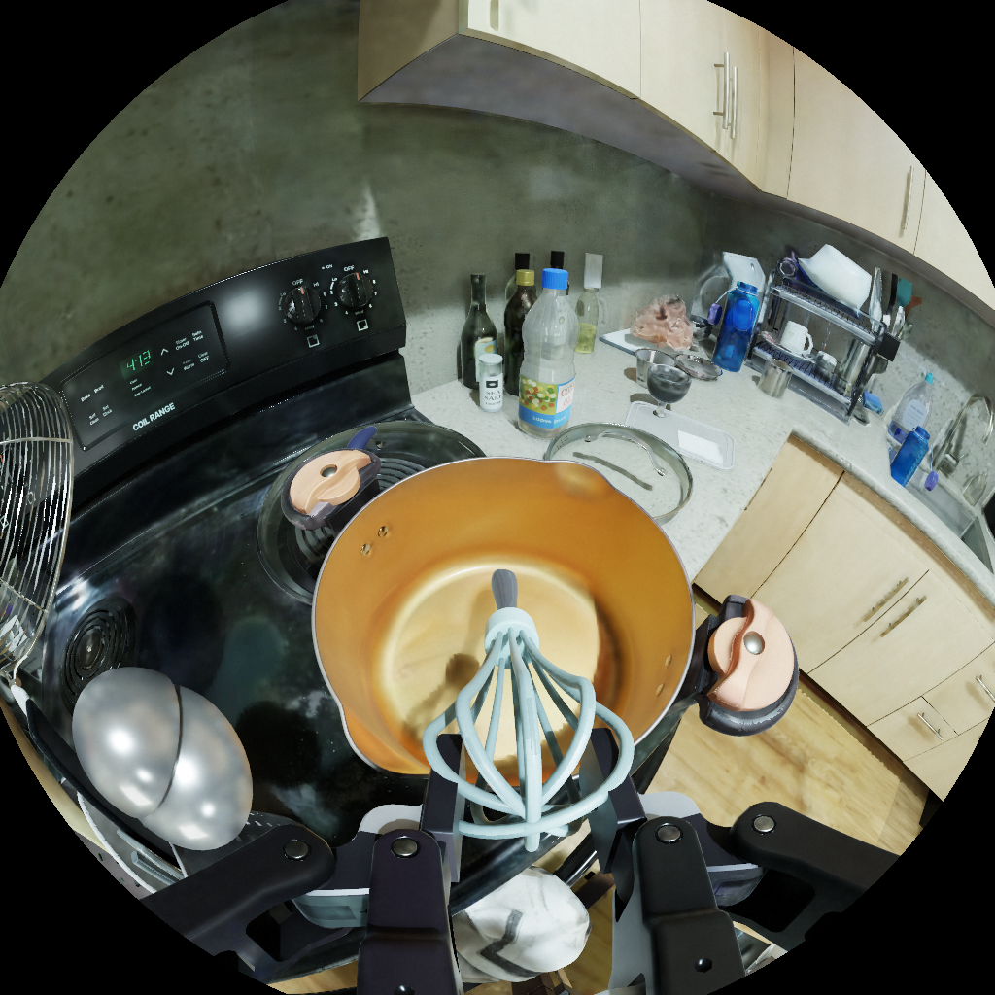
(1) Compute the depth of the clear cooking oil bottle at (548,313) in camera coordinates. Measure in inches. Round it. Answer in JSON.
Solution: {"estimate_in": 19}
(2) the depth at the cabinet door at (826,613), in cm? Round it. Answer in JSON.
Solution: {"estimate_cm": 79}
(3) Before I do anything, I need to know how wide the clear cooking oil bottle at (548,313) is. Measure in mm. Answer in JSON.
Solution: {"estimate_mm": 81}
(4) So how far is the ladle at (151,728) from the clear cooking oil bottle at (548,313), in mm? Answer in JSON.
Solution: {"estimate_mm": 562}
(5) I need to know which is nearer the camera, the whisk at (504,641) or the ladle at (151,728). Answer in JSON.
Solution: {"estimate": "ladle"}
